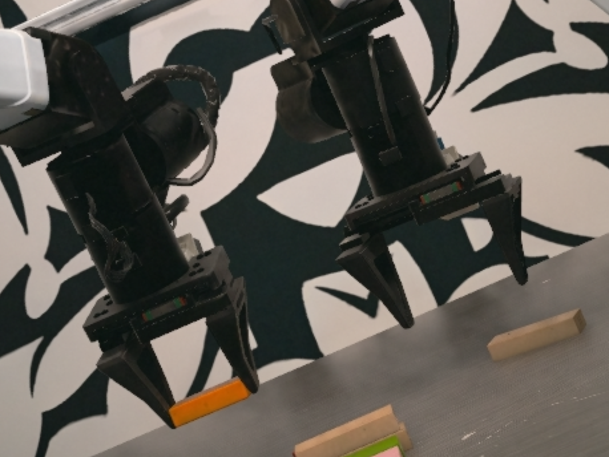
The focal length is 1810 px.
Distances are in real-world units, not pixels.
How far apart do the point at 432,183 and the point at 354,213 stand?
2.50 inches

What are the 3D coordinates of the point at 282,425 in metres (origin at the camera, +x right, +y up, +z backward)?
(-0.018, -0.166, -1.532)

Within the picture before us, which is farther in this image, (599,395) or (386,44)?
(386,44)

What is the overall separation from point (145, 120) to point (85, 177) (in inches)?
3.22

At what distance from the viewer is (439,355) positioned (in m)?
1.535

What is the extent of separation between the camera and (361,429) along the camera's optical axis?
128.0cm

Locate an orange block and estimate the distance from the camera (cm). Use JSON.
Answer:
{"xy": [180, 417], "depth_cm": 129.3}

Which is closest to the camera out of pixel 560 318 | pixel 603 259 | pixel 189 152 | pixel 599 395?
pixel 599 395

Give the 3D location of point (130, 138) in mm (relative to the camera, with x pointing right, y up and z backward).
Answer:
(-122, 63, -1278)

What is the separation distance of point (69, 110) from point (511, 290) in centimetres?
60.2

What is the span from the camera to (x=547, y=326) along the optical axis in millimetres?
1400

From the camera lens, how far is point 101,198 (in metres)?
1.235

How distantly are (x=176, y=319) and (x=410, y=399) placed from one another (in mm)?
256

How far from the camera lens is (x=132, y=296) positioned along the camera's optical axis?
4.114ft

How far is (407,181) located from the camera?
1326mm

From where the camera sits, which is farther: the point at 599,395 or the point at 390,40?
the point at 390,40

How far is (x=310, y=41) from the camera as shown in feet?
4.301

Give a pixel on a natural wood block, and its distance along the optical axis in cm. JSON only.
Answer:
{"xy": [577, 322], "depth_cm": 139.6}

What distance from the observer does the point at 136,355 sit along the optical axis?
1.285 meters
